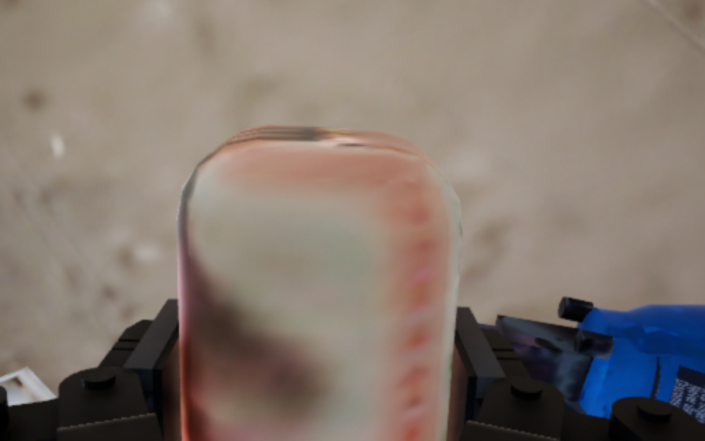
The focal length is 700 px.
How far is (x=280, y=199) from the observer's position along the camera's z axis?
0.371 feet

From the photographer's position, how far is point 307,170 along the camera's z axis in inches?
4.55

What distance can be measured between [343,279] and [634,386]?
184 mm

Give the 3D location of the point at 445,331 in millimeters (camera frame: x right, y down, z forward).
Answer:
(16, 19, 123)

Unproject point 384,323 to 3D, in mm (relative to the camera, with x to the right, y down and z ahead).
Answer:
(5, 17, 117)

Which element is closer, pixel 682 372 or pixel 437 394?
pixel 437 394

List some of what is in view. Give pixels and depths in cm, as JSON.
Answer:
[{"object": "rounded rectangular block", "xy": [296, 248], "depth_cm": 11.3}]

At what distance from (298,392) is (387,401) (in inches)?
0.61

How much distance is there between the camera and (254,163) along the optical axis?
4.56 inches

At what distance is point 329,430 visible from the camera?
12.1 cm

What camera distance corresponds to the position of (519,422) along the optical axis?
103 millimetres

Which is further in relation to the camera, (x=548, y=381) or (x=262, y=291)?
(x=548, y=381)

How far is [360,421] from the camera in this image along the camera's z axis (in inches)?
4.76

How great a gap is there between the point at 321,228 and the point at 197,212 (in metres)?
0.021

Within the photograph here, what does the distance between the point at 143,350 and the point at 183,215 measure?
2.6 centimetres

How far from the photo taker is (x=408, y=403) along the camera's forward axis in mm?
121

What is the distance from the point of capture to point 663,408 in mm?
106
